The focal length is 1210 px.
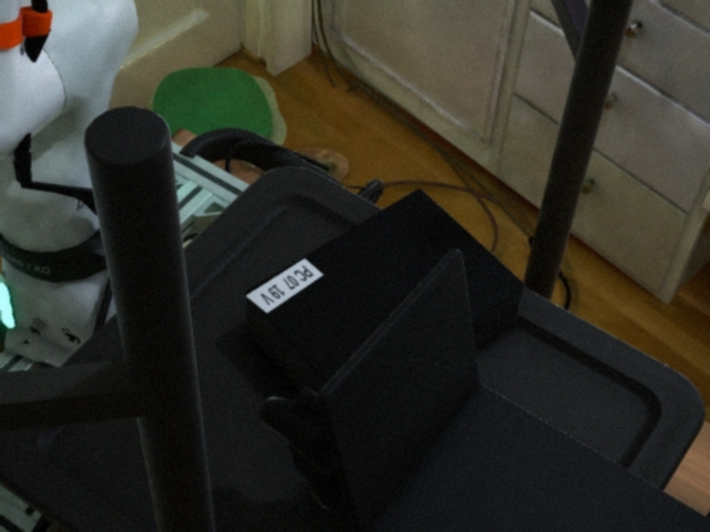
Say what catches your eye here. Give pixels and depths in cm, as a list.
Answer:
- drawer (625, 225): 242.4 cm

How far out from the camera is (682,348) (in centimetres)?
242.1

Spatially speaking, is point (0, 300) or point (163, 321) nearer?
point (163, 321)

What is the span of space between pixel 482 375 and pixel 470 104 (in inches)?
60.47

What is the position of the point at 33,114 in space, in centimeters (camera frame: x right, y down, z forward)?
(-27.1, -12.8, 102.5)

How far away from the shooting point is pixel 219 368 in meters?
1.11

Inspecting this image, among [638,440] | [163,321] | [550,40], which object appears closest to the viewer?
[163,321]

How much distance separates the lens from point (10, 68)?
0.98 meters

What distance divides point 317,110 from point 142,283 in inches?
89.83

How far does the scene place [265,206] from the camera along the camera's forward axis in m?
1.23

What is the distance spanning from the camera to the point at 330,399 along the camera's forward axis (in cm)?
82.3

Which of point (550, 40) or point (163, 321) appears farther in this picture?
point (550, 40)

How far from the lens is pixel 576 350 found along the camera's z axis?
1.13m

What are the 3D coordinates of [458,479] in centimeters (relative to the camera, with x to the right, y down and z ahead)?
(8.3, 17.0, 96.7)

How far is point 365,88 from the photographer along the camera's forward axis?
9.067ft

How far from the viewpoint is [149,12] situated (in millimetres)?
2584

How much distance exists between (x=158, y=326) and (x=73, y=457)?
1.771ft

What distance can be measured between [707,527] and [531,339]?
0.26 m
